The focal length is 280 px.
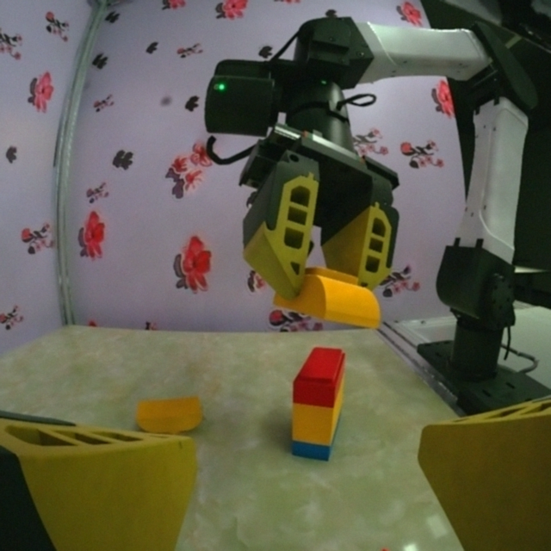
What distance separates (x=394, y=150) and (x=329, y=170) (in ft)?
1.64

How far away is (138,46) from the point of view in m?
0.50

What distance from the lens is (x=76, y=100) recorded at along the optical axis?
0.50 metres

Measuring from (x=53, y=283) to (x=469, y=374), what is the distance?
2.704 feet

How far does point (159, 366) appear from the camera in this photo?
0.38 metres

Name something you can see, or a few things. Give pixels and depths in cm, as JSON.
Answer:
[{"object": "yellow toy brick", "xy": [343, 292], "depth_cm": 12.2}]

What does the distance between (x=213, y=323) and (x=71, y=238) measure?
0.43 metres

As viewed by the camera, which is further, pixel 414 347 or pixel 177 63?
pixel 177 63

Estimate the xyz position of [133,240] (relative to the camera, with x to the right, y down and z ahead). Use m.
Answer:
(-0.321, -0.079, 0.564)

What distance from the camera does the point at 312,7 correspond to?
0.49 m

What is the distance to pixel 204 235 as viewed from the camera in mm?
564

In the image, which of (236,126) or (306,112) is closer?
(306,112)

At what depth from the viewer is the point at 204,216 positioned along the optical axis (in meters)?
0.56

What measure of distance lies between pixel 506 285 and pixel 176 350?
1.556ft

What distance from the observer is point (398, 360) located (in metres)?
0.38

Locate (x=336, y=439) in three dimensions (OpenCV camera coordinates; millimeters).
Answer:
(56, 151, 220)

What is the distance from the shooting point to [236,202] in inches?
21.88

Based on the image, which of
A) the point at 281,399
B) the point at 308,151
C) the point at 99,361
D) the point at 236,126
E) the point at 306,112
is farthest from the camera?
the point at 99,361
